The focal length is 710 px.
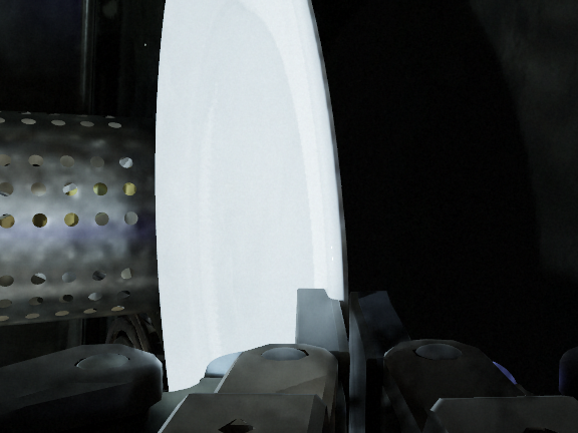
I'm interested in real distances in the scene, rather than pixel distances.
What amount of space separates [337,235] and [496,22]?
95 millimetres

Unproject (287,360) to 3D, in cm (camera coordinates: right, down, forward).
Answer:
(0.0, 1.6, 7.8)

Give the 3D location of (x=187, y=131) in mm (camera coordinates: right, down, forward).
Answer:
(-41, -34, 286)

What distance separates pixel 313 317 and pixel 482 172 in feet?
0.327

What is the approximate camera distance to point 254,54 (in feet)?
0.661

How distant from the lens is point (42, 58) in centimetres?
52.4

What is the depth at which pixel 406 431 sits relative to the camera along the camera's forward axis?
0.221 feet

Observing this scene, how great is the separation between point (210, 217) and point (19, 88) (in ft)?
1.044

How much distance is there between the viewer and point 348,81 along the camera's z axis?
0.793 feet

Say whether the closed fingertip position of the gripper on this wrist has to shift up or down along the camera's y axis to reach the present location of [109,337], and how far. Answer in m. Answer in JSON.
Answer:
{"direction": "down", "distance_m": 0.063}

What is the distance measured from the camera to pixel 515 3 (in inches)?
6.84

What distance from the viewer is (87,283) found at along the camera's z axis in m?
0.372

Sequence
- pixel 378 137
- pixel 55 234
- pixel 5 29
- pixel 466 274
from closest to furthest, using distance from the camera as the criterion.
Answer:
pixel 466 274, pixel 378 137, pixel 55 234, pixel 5 29

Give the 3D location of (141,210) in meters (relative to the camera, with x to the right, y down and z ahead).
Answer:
(-0.077, -0.003, 0.374)

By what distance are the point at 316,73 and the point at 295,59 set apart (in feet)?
0.061

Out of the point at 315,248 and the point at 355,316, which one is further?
the point at 315,248

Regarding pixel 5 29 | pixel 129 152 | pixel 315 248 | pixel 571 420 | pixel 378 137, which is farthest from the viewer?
pixel 5 29

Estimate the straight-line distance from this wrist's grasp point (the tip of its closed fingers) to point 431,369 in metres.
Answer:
0.052

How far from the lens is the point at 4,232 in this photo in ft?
1.125

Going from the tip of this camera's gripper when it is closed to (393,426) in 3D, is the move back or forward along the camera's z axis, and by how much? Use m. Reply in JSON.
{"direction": "back", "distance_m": 0.048}

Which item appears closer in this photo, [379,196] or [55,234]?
[379,196]

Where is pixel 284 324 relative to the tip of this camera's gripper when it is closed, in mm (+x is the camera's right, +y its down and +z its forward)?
(-10, 5, 58)

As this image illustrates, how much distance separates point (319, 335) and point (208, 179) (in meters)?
0.184

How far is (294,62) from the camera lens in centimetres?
14.0

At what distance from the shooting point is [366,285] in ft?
0.779

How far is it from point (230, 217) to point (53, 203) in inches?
5.90

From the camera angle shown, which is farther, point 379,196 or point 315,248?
point 379,196
